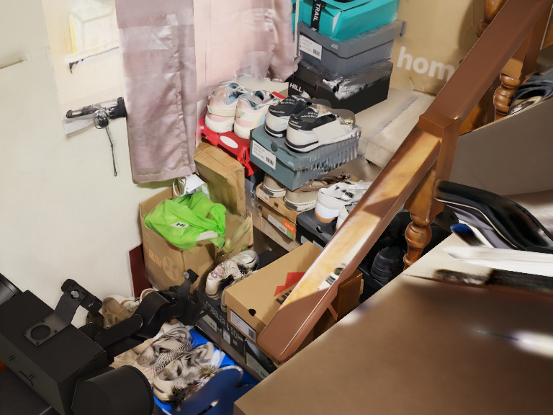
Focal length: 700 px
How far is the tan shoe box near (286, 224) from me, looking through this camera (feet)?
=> 7.0 feet
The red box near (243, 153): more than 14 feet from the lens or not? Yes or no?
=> no
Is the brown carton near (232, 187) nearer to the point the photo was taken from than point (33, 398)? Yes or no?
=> no
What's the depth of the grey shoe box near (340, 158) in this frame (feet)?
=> 6.8 feet
